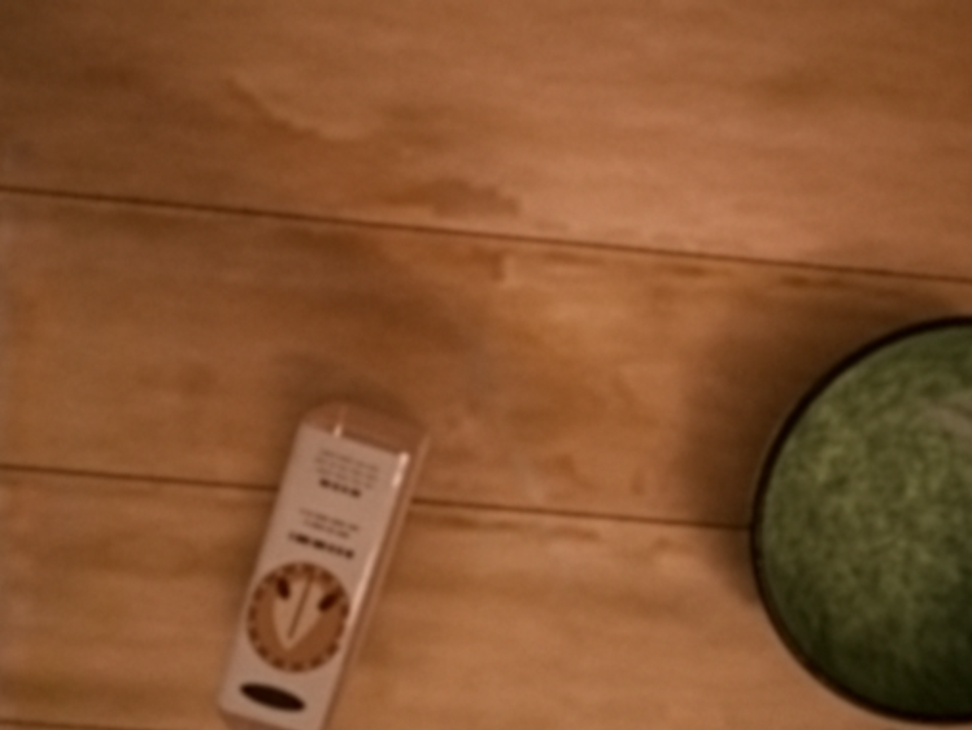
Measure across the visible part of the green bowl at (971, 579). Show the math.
Actual span ≈ 20.0 cm
Edges: (934, 318), (934, 725)
Span in pixels = 725 - 318 = 407 px
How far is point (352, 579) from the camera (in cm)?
23.5
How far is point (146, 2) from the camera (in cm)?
26.7
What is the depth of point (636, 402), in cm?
28.7
